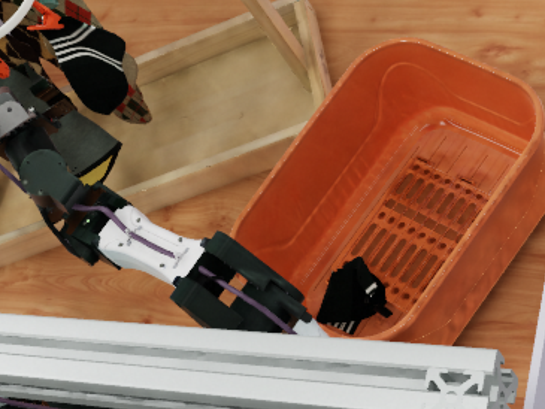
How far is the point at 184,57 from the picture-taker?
2.313 meters

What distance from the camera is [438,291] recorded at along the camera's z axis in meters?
1.839

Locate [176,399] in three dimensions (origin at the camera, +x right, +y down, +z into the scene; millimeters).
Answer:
(-53, 108, 887)

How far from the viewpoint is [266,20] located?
6.789ft

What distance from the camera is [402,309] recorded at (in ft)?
6.536

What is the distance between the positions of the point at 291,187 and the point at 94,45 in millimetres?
308

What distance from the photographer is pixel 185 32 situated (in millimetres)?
2379

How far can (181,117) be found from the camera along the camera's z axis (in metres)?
2.292

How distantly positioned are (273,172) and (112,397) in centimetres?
106.3

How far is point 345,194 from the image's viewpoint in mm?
2085

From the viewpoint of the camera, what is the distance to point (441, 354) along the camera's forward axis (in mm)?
826

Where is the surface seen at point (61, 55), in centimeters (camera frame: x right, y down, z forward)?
(-25.9, -18.3, 193.1)
